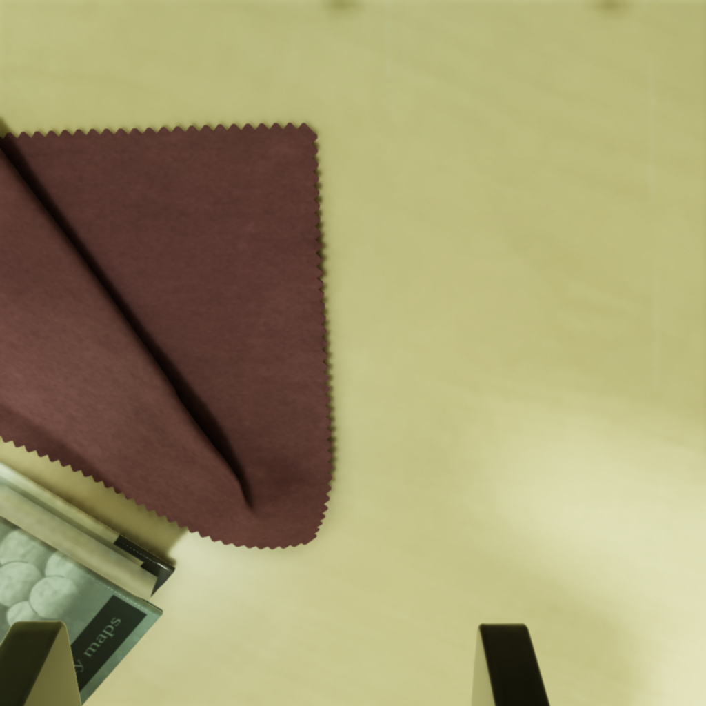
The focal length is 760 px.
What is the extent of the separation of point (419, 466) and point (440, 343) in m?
0.046

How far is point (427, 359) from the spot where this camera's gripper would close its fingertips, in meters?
0.142

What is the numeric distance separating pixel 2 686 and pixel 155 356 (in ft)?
0.512

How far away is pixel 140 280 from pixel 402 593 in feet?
0.492

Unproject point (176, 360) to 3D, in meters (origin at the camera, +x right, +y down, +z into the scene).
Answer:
(-0.058, 0.002, 0.249)

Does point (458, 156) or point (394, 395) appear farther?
point (394, 395)

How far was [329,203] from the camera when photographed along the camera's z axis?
23.0 cm

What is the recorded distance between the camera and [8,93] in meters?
0.218

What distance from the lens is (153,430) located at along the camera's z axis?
0.831 feet

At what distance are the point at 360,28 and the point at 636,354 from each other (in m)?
0.134

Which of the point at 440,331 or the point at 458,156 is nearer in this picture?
the point at 458,156

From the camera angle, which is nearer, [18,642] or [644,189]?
[18,642]

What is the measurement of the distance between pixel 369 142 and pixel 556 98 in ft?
0.181

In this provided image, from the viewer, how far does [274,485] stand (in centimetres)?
25.7

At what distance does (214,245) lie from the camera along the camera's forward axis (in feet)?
0.767

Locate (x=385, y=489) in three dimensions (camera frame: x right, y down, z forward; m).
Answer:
(0.012, 0.049, 0.269)

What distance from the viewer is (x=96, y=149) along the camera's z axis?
0.223m

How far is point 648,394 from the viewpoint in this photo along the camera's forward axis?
0.834ft

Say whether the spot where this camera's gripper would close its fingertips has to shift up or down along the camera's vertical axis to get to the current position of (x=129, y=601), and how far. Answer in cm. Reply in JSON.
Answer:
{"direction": "down", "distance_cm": 3.6}

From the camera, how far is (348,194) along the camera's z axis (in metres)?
0.229

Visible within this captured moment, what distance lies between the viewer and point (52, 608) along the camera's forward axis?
0.252 metres

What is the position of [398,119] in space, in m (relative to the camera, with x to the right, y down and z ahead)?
(0.013, -0.068, 0.221)

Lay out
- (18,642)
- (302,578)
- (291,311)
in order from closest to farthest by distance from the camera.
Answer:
(18,642), (291,311), (302,578)

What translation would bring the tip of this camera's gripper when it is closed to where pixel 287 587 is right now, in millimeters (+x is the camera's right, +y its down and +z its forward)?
(-12, 42, 165)

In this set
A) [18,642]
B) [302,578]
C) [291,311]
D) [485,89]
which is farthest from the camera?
[302,578]

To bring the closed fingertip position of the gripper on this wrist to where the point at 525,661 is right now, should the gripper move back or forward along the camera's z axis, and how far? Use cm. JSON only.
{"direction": "back", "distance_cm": 1.7}

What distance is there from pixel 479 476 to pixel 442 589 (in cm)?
5.0
